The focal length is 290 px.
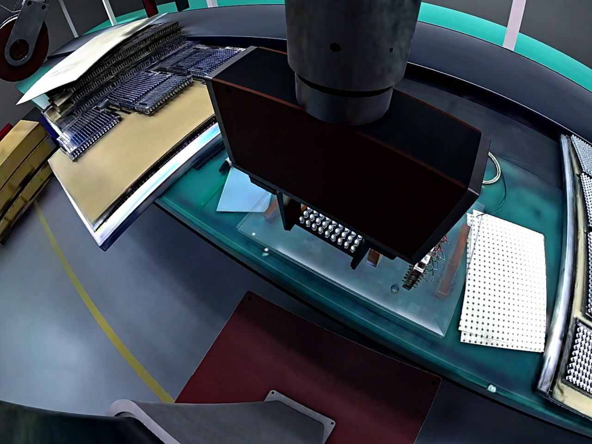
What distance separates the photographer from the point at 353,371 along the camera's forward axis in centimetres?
62.0

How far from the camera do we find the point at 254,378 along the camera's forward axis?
63.4cm

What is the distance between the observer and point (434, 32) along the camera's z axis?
0.69m

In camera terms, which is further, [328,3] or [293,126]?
[293,126]

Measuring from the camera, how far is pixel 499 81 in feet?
1.64

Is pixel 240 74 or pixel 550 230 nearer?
pixel 240 74

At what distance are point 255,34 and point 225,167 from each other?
23.49 inches

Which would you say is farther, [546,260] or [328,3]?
[546,260]

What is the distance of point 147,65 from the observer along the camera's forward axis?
2.219 feet

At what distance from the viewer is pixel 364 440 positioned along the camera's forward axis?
51.7 centimetres

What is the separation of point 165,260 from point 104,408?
2.465 feet

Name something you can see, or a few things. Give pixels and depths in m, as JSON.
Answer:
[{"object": "white dotted sheet", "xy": [510, 316], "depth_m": 0.249}, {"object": "tray", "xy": [200, 145], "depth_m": 0.444}]

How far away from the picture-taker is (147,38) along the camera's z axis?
0.66m

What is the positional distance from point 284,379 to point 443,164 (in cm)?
66.8

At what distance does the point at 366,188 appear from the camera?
0.462 feet

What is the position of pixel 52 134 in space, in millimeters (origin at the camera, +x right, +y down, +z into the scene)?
(-718, -257, 595)

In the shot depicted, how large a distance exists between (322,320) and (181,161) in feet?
2.59

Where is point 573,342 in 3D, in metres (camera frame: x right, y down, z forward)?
(0.301, 0.131, 0.183)
